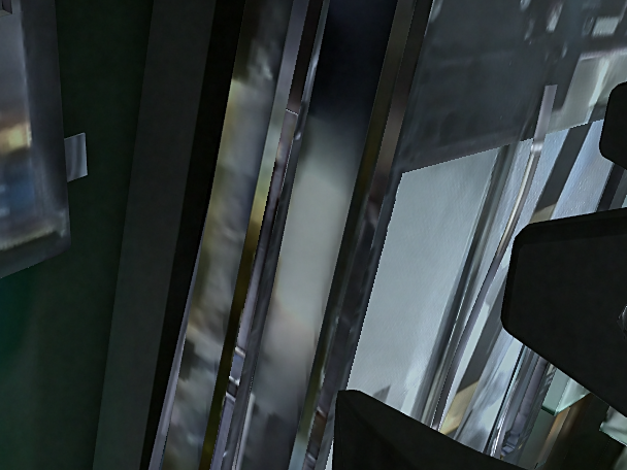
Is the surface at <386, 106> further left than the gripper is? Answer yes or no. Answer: no
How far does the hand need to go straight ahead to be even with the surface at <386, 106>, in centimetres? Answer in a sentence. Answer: The forward distance from the fingertips along the gripper's pointing direction to the surface at <386, 106> is 9.5 centimetres.
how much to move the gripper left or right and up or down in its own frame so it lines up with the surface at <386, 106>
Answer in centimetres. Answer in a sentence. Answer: To line the gripper up with the surface at <386, 106> in its own frame, it should move 4.1 centimetres to the right and 1.9 centimetres up.
